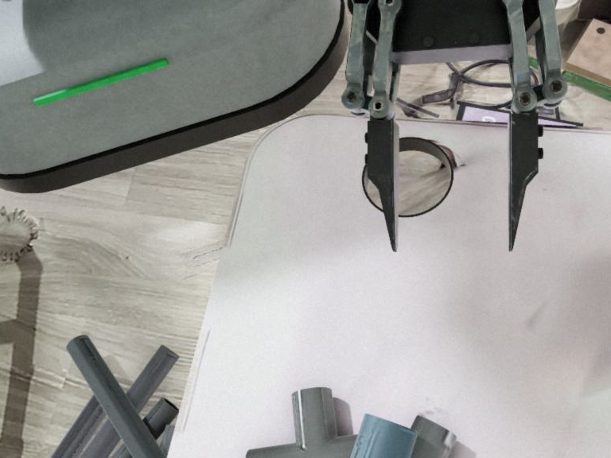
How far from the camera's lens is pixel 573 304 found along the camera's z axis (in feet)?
1.602

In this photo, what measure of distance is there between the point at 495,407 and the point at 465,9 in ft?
0.983

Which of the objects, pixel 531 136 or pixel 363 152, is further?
pixel 363 152

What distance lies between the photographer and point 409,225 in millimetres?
545

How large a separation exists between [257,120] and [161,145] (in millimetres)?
128

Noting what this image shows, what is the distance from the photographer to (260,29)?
73.3 cm

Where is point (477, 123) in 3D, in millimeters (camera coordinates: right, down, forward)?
(151, -92, 570)

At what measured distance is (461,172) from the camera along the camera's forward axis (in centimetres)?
55.4

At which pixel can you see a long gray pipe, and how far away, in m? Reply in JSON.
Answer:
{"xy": [88, 359], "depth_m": 0.789}

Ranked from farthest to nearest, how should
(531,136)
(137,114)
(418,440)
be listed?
(137,114), (418,440), (531,136)

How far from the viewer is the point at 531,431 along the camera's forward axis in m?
0.459

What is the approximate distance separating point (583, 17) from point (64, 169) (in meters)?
0.726

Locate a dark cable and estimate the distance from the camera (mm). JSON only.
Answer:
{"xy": [454, 77], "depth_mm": 886}

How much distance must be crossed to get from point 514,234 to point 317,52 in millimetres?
591

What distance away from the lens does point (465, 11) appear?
28.5 cm

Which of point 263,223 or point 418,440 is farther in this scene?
point 263,223

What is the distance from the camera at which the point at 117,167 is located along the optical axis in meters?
0.884

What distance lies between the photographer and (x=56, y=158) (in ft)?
2.786

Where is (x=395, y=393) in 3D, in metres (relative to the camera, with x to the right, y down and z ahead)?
(0.068, 0.124, 0.491)
